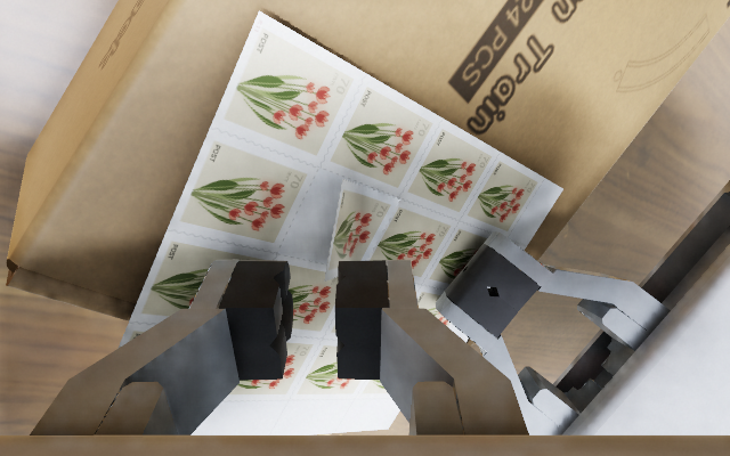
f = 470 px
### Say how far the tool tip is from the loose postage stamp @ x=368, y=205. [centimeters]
Roughly 2.4 centimeters.

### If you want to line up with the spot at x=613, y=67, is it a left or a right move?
Confirmed: right.

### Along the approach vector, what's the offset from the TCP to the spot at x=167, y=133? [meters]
Something like 0.007 meters.

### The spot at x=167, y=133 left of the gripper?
Yes.

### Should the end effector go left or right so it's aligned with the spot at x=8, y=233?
Left, no doubt.

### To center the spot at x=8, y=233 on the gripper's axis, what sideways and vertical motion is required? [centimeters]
Shift 10.4 centimeters to the left and 1.6 centimeters down.

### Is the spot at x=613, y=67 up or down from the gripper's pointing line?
For pointing at the spot at x=613, y=67, the required vertical shift in the gripper's frame is up.

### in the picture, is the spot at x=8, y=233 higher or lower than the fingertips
In the picture, the spot at x=8, y=233 appears higher than the fingertips.

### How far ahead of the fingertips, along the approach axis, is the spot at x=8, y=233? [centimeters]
Estimated 4.7 centimeters.

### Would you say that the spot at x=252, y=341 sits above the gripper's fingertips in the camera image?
No.

